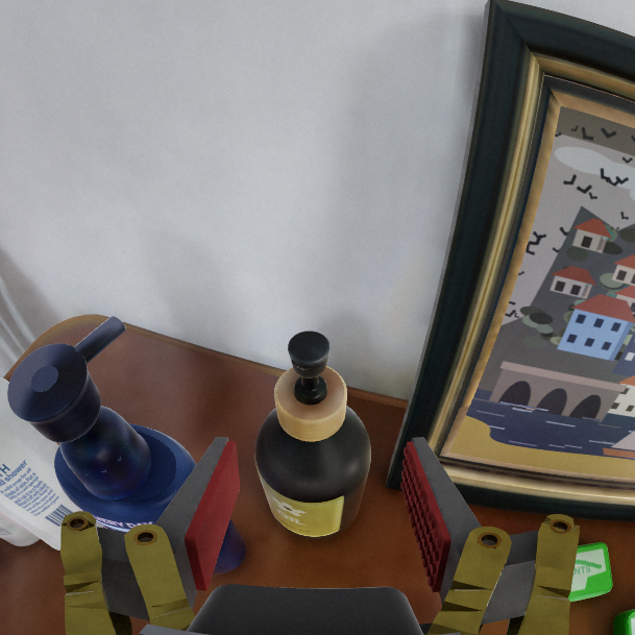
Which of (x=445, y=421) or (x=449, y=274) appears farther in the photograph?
(x=445, y=421)

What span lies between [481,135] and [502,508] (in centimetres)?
29.9

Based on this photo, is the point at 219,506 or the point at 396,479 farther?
the point at 396,479

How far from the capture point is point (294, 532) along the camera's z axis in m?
0.295

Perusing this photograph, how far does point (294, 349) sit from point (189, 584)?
0.360 ft

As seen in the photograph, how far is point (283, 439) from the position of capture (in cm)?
22.7

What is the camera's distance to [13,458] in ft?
0.666

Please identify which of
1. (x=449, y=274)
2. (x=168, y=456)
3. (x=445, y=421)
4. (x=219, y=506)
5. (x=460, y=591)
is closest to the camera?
(x=460, y=591)

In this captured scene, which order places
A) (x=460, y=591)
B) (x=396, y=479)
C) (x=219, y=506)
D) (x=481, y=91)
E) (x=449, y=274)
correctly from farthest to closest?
(x=396, y=479)
(x=449, y=274)
(x=481, y=91)
(x=219, y=506)
(x=460, y=591)

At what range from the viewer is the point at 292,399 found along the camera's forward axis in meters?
0.206

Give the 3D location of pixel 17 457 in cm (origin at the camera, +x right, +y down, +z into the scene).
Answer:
(-18.9, 9.1, 20.6)

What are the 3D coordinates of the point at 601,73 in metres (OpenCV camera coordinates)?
(0.127, -0.107, 0.132)

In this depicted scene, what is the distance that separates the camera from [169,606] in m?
0.065

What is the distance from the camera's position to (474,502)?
314 millimetres

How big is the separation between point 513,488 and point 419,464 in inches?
9.28

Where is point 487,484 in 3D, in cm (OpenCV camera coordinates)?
(14.0, 14.0, 30.7)

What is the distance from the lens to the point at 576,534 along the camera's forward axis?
0.078 meters

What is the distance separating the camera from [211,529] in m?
0.108

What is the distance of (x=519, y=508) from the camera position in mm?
305

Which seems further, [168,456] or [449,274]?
[449,274]

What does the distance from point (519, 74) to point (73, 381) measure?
0.218 meters

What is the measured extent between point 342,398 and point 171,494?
9.5cm

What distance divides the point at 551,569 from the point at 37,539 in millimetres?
402
